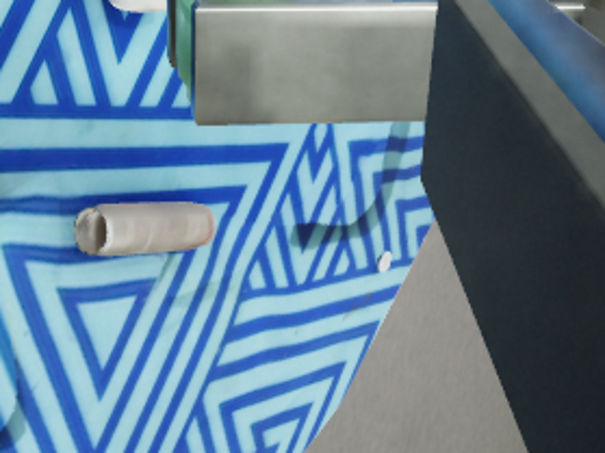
Prompt: How much distance separates the camera from the spot at pixel (144, 128), in cm?
Response: 42.5 cm.

Prompt: What distance separates the pinkish-beige thread spool seen at (116, 222) from the spot at pixel (575, 384), in cm?
Response: 34.6 cm.

Prompt: Give the depth of the spot at pixel (575, 384) relative to the camera. (Unit: cm)
Response: 6.6 cm.

